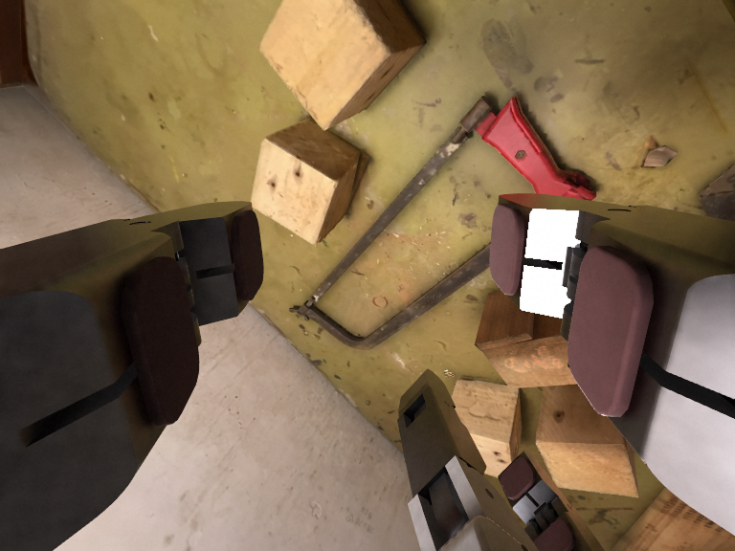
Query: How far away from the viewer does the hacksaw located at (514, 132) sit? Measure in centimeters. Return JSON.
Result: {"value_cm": 27.8}
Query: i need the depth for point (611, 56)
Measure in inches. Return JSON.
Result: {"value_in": 9.8}
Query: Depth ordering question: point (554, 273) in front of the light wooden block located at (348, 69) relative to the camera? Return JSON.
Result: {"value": true}
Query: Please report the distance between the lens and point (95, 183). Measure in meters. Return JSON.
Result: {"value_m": 0.555}
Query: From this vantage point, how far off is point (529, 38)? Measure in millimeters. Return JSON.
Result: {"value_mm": 263}
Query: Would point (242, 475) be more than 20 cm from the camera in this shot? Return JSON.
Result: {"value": true}
